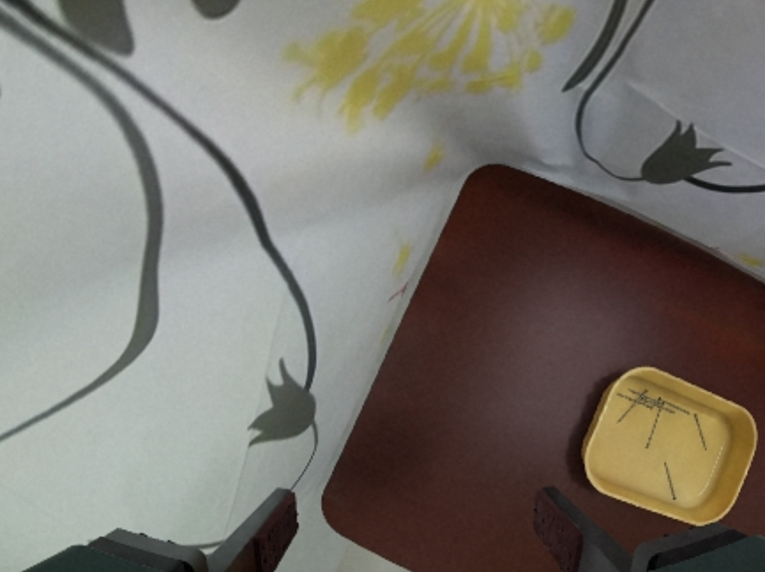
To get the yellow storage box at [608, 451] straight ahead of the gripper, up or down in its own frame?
down

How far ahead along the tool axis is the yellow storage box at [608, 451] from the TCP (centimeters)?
34.7

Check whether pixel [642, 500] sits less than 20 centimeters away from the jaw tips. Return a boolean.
false

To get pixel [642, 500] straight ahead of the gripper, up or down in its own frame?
down

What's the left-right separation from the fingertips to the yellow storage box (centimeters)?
right: 26.6

